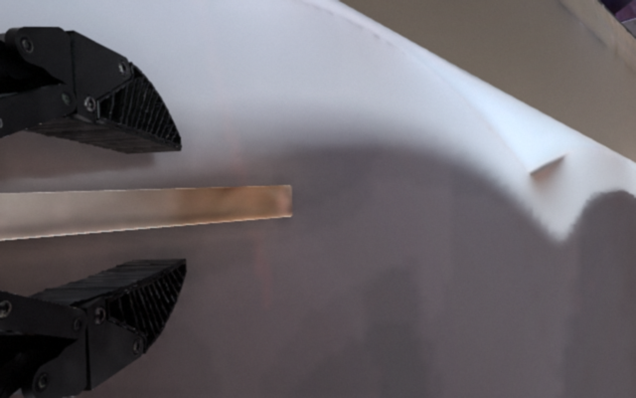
Looking at the surface at (235, 179) and the wooden batten at pixel (18, 220), the one further back is the surface at (235, 179).
Between the surface at (193, 198) and the surface at (417, 176), the one that lies farther from the camera is the surface at (417, 176).
Relative to the surface at (24, 198), the surface at (412, 151) is further back by 16.7 centimetres.
The surface at (268, 43) sits 24.7 centimetres from the camera.
Measured in 3D, the distance from the wooden batten at pixel (18, 220) to the surface at (193, 198) is 6.9 centimetres.
The camera sees the surface at (578, 184) at a depth of 51.8 centimetres.
